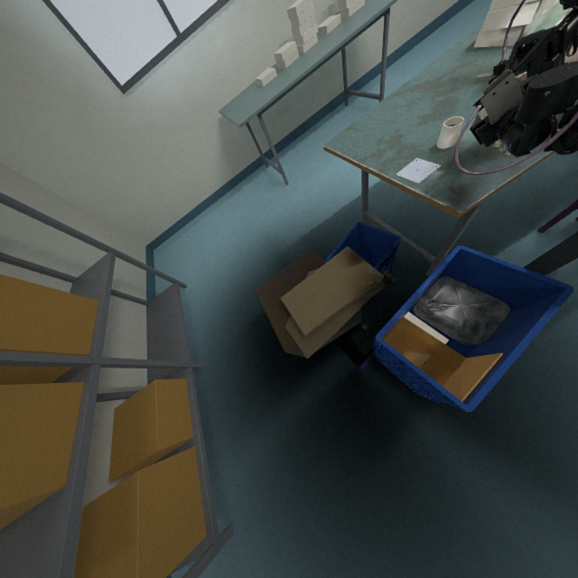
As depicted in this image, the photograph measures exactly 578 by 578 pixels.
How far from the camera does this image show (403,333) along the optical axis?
816 millimetres

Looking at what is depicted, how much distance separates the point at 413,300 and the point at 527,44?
667mm

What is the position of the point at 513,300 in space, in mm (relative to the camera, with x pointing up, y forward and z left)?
(-43, 664, -856)

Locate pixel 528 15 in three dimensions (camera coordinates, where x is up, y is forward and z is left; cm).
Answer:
(104.9, 66.8, -92.0)

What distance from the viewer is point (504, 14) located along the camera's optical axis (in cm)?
70.2

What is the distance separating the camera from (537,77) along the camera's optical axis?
33.6 centimetres

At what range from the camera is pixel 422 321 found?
33.25 inches

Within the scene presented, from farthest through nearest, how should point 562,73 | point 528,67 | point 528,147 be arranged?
point 528,67, point 528,147, point 562,73

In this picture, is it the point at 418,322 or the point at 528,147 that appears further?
the point at 418,322

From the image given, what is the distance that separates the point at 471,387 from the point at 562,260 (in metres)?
0.49

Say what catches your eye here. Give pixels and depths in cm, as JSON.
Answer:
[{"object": "blue crate", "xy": [508, 285], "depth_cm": 63.6}, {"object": "cardboard sheet", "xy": [311, 340], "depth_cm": 87.2}, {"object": "white led circuit board", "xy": [417, 178], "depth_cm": 63.8}, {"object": "flat cardboard box", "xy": [337, 291], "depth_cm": 88.9}, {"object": "white tub", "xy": [449, 125], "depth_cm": 62.4}, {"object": "plastic bag", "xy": [461, 311], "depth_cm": 71.7}]

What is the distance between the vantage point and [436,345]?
0.75 metres

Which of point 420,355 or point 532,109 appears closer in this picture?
point 532,109

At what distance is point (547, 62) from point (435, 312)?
72.4 centimetres

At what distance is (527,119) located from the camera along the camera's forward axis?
1.179 ft

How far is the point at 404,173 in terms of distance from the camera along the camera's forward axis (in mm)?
668

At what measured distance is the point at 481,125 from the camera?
46.0 centimetres

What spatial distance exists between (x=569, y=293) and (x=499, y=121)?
0.53m
